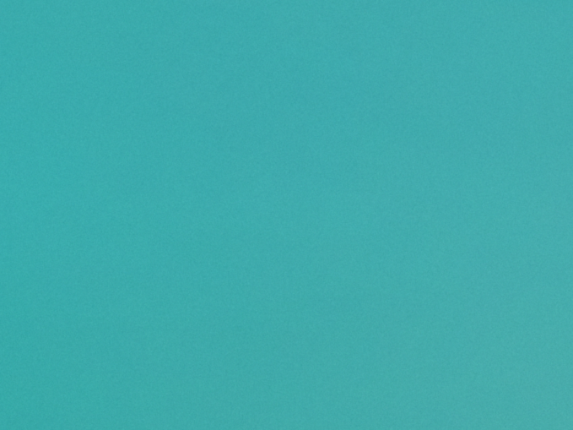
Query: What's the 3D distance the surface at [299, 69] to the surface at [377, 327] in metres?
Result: 0.049 m
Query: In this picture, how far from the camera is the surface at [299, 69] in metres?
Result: 0.387 m
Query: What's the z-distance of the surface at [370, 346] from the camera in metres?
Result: 0.357 m
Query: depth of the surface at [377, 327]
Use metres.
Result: 0.359 m
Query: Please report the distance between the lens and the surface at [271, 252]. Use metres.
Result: 0.366 m
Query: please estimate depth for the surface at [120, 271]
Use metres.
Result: 0.361 m
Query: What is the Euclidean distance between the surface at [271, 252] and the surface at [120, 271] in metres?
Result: 0.022 m
